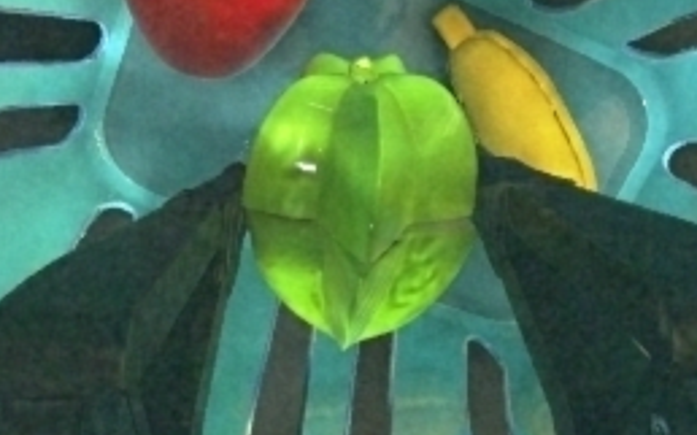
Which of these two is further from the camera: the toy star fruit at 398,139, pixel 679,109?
Of the toy star fruit at 398,139 and pixel 679,109, the more distant from the viewpoint is pixel 679,109.
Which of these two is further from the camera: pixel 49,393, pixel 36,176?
Of pixel 49,393 and pixel 36,176, the more distant from the viewpoint is pixel 36,176.
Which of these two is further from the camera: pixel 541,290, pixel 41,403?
Of pixel 541,290 and pixel 41,403, the more distant from the viewpoint is pixel 541,290.
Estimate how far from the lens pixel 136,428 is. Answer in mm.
The distance from the camera to pixel 136,428 comes out to 85 millimetres.
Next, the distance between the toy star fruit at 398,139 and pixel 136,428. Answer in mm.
The toy star fruit at 398,139 and pixel 136,428 sit about 67 millimetres from each other.
